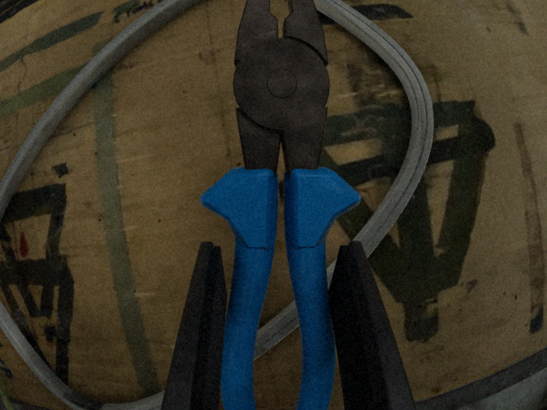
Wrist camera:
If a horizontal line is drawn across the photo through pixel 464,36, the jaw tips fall below it.
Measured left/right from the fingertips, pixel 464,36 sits 137 millimeters right.
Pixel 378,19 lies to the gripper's right.
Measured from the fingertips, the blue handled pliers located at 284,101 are 58 millimeters away.
